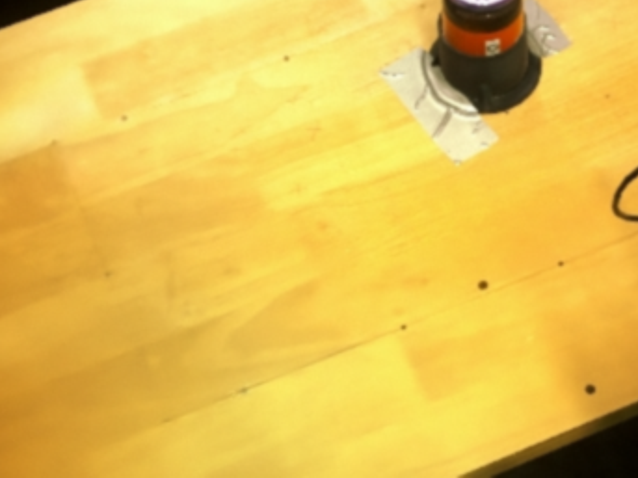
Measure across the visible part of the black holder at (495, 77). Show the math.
Actual span ≈ 10.0 cm
Edge pixels: (431, 62), (541, 62)
Span in the image = 541 - 431 = 110 px
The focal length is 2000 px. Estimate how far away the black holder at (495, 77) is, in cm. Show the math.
Distance = focal length * actual span / span in the image = 2000 * 10.0 / 110 = 181.8 cm
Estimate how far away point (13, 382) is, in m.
1.67
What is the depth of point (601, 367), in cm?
165.5
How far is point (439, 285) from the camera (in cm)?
170.5
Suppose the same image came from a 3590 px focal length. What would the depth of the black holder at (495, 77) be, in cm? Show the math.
Distance = focal length * actual span / span in the image = 3590 * 10.0 / 110 = 326.4 cm
